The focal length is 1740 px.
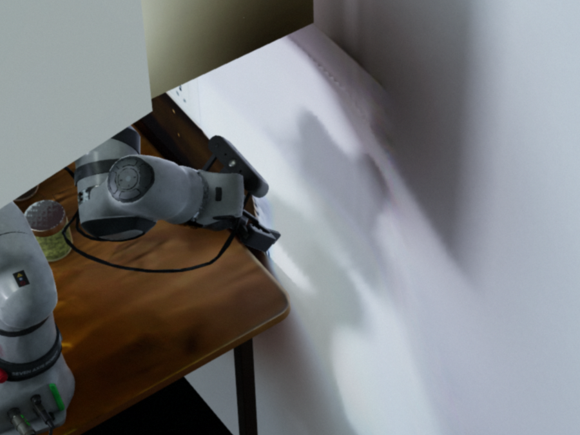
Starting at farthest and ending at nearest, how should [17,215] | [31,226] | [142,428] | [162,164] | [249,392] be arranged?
1. [142,428]
2. [249,392]
3. [31,226]
4. [17,215]
5. [162,164]

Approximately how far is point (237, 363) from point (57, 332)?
0.51 metres

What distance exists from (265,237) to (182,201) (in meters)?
0.20

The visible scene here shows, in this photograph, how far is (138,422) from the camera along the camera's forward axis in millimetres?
3781

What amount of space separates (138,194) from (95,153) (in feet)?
0.43

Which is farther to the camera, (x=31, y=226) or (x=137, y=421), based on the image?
(x=137, y=421)

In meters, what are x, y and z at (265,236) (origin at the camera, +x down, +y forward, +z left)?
(0.029, 2.663, 0.037)

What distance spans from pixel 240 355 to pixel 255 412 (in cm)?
19.0

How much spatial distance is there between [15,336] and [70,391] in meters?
0.21

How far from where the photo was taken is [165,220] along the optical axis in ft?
8.40

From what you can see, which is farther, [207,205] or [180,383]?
[180,383]

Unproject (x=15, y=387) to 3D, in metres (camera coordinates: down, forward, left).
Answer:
(0.278, 2.834, 0.449)

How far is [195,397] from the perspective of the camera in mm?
3825

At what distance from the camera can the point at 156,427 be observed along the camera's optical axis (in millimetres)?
3770

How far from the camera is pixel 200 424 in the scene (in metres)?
3.77

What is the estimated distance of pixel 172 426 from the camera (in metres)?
3.77

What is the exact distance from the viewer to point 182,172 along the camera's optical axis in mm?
2522

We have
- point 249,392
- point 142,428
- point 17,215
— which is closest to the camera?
point 17,215

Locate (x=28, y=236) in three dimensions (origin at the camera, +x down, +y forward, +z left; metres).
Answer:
(0.029, 2.687, 0.405)

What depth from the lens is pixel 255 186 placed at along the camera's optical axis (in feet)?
8.46

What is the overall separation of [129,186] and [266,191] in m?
0.24

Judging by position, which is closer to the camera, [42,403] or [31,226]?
[42,403]

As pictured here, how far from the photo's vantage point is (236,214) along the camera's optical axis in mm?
2557
